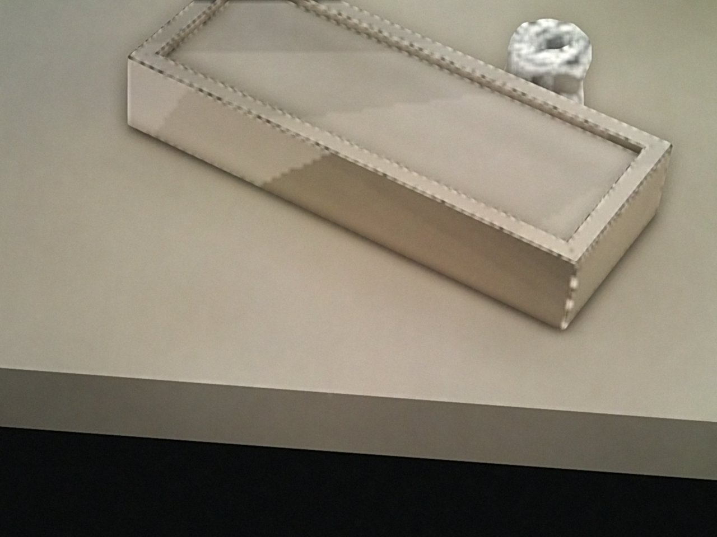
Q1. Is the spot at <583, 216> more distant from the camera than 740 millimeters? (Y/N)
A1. N

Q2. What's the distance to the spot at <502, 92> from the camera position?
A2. 467 millimeters

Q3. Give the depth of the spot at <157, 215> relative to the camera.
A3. 456 millimeters

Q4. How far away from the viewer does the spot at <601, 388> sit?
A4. 430 millimeters

